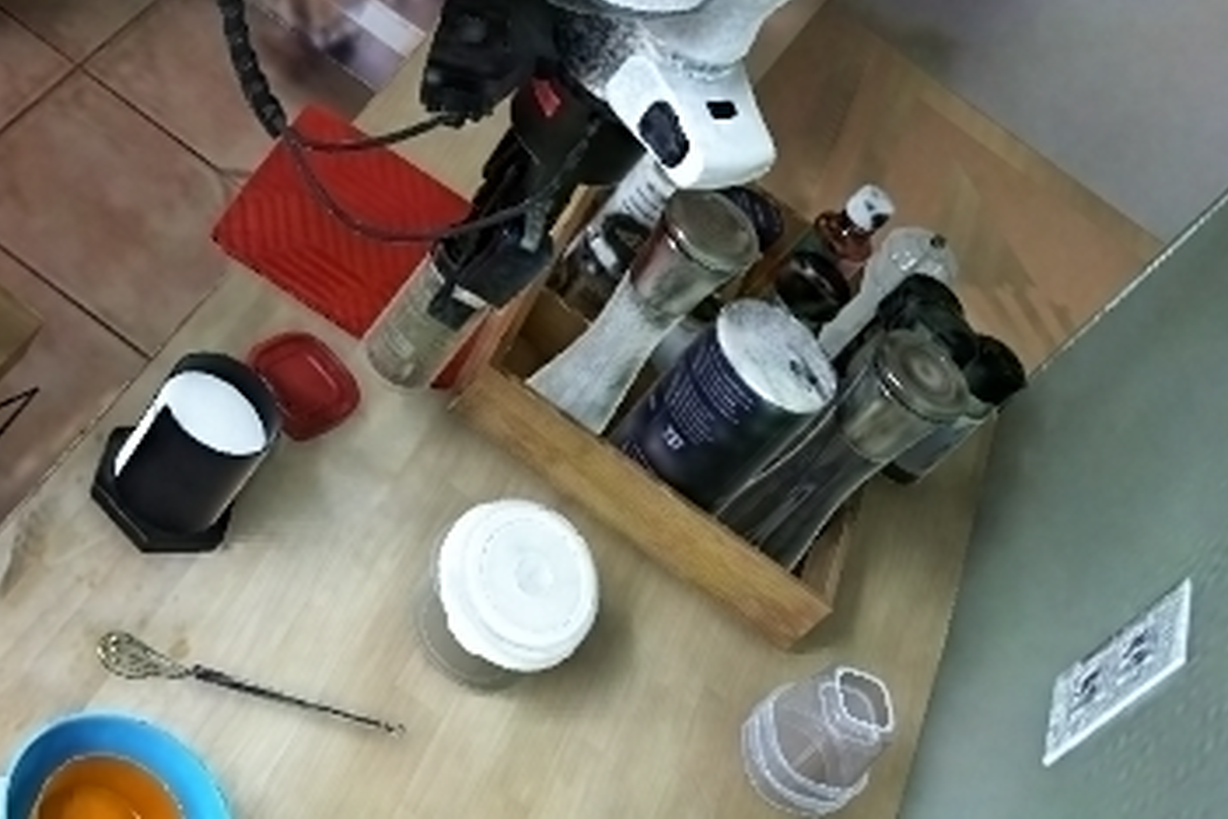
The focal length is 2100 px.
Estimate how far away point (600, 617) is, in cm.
127.1
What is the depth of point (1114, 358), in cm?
147.5
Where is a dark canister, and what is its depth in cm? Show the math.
Position in the image: (704, 390)
Edges: (660, 479), (804, 325)
Apparent size = √((804 − 660)² + (479 − 325)²) = 211 px
Actual size ≈ 13.1 cm
Depth = focal length × actual size / apparent size = 2100 × 13.1 / 211 = 130.4 cm
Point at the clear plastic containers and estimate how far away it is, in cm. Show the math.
Position in the image: (834, 757)
Edges: (766, 764), (891, 706)
Apparent size = √((891 − 766)² + (764 − 706)²) = 138 px
Actual size ≈ 8.0 cm
Depth = focal length × actual size / apparent size = 2100 × 8.0 / 138 = 121.7 cm
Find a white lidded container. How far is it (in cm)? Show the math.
Position in the image: (516, 586)
Edges: (519, 501), (519, 668)
Apparent size = 668 − 501 = 167 px
Actual size ≈ 9.1 cm
Depth = focal length × actual size / apparent size = 2100 × 9.1 / 167 = 114.4 cm
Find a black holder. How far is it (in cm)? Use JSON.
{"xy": [176, 467], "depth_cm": 110.6}
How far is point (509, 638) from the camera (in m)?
1.130
